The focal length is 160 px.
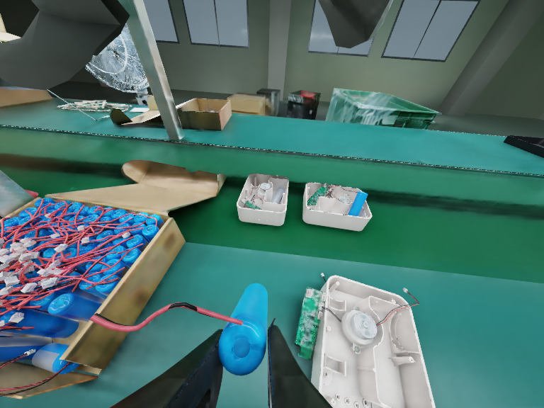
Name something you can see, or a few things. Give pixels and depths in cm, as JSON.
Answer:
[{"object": "blue battery", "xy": [52, 363], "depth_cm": 14.6}, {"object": "white plastic housing", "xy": [357, 321], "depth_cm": 18.0}]

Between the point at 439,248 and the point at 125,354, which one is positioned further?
the point at 439,248

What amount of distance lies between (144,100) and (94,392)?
1.31m

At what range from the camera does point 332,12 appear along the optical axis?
0.01m

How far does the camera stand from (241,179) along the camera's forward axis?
1.488 feet

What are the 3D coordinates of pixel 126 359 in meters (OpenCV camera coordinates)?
(-0.161, 0.172, 0.181)

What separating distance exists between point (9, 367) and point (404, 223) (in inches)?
23.48

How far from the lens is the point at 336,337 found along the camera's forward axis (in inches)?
7.72

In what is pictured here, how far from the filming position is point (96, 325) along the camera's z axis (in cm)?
15.2

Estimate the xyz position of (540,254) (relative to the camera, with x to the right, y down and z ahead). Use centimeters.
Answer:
(51.9, 9.8, 31.6)

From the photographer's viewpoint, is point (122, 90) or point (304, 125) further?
point (122, 90)

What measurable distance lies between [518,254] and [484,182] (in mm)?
316

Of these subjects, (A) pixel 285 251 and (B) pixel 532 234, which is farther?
(B) pixel 532 234

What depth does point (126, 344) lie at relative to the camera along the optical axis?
0.19m

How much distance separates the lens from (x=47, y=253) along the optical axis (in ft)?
0.62

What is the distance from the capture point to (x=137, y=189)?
35.3 cm

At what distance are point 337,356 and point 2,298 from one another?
328 millimetres

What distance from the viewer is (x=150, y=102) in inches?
32.05
